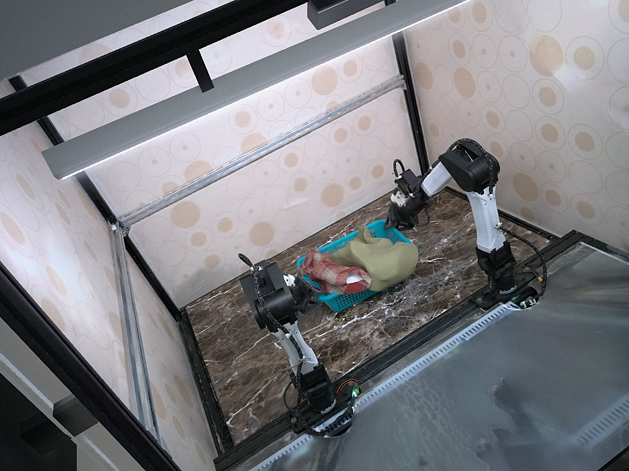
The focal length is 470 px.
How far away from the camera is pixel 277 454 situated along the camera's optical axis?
113.9cm

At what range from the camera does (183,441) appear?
40.27 inches

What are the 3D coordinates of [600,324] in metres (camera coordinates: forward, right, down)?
(1.142, 0.701, 0.218)

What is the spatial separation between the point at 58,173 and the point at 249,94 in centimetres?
23.9

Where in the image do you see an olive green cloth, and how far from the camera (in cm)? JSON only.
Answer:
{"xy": [383, 256], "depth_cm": 139.2}

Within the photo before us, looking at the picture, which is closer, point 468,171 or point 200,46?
point 200,46

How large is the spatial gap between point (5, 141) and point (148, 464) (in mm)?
722

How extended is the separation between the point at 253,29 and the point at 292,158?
47.3 centimetres

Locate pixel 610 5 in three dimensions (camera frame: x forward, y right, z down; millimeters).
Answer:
(1014, 644, -501)

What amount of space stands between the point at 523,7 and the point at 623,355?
89.7 centimetres

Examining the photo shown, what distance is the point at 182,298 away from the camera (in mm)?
1812

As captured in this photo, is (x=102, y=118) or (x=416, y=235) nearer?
(x=102, y=118)

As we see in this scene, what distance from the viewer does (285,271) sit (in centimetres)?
176.3

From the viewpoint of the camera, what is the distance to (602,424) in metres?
0.955

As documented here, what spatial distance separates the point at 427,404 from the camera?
1118 millimetres

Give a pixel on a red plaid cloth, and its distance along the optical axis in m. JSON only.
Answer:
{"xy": [340, 284], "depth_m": 1.369}

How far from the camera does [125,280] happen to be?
120.4 cm

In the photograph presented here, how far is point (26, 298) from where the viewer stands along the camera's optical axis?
555mm
